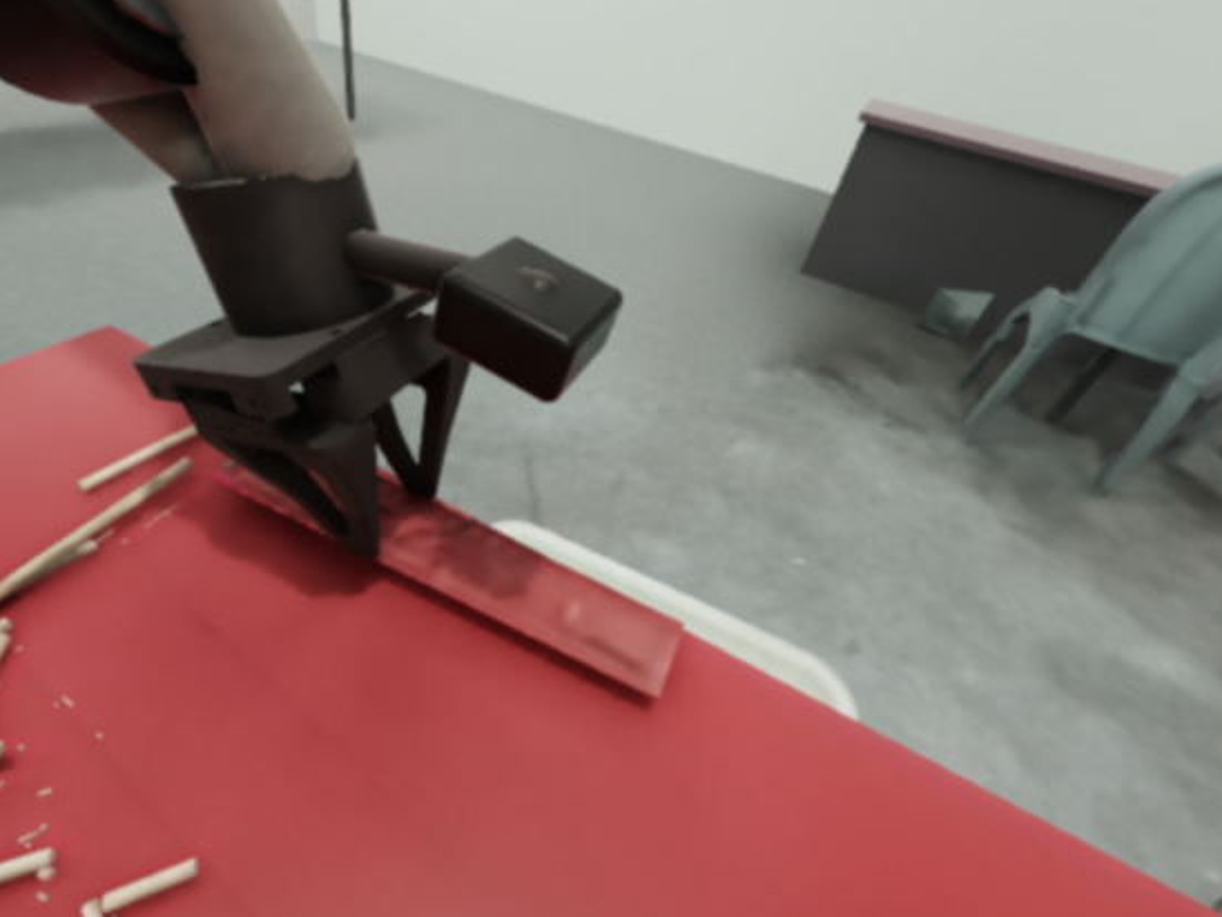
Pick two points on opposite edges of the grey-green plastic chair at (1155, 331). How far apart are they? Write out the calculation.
Physical span ~ 38.5 cm
Endpoints: (1094, 270), (1208, 383)
Span in the image = sqrt((1208 - 1094)**2 + (383 - 270)**2) = 161 px
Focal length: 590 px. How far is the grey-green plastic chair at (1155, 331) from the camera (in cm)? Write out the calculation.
Depth = focal length * physical span / span in the image = 590 * 38.5 / 161 = 141.1 cm
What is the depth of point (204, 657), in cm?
21.8
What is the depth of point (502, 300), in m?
0.154
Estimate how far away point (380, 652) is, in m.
0.230
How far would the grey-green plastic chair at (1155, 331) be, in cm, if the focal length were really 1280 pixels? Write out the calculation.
Depth = focal length * physical span / span in the image = 1280 * 38.5 / 161 = 306.1 cm
